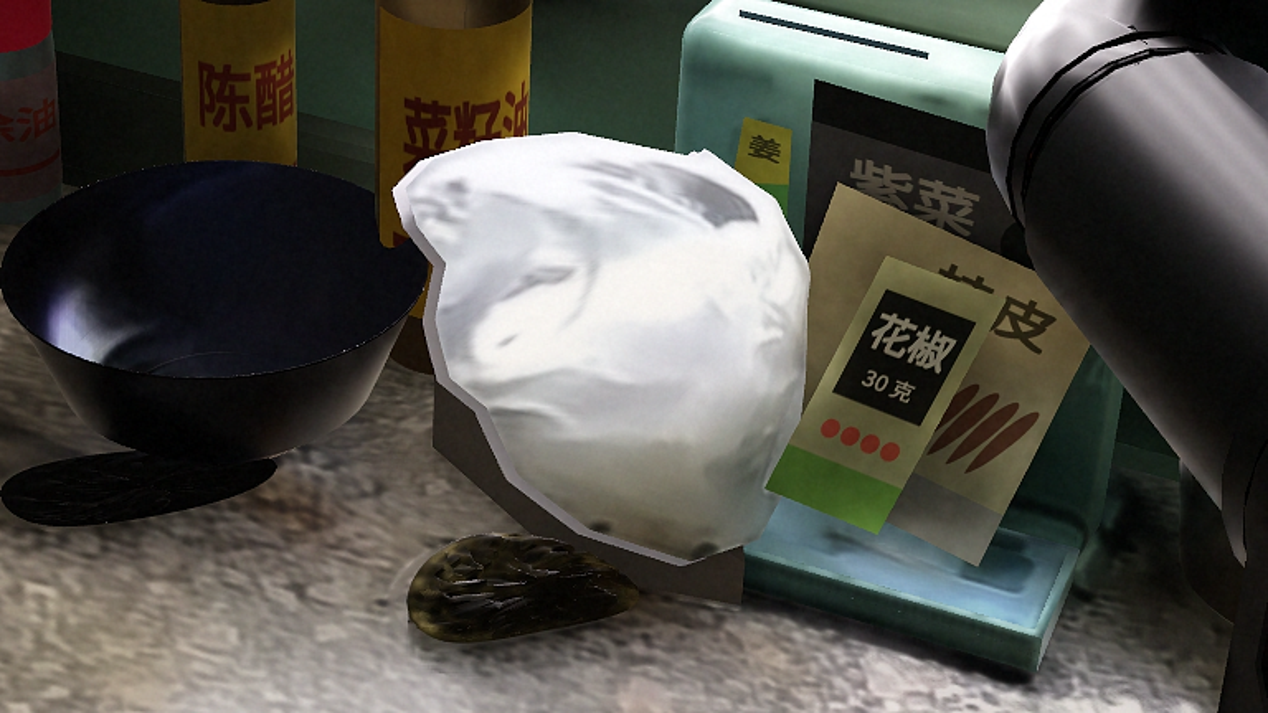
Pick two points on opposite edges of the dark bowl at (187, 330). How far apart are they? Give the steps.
Actual size ≈ 20.0 cm
Opposite edges: (9, 311), (411, 311)
Apparent size = 411 - 9 = 402 px
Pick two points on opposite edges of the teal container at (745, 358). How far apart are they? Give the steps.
Actual size ≈ 28.2 cm
Opposite edges: (694, 597), (821, 13)
Apparent size = √((821 - 694)² + (597 - 13)²) = 598 px
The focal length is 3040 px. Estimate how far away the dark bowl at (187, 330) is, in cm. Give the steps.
Distance from the camera = focal length · actual size / apparent size = 3040 · 20.0 / 402 = 151.2 cm
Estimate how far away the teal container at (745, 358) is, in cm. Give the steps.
Distance from the camera = focal length · actual size / apparent size = 3040 · 28.2 / 598 = 143.4 cm
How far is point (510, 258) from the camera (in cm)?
137.5
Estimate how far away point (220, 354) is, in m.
1.610
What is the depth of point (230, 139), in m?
1.612
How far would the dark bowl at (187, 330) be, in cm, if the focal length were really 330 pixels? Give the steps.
Distance from the camera = focal length · actual size / apparent size = 330 · 20.0 / 402 = 16.4 cm
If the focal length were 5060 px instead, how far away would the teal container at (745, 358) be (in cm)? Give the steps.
Distance from the camera = focal length · actual size / apparent size = 5060 · 28.2 / 598 = 238.6 cm
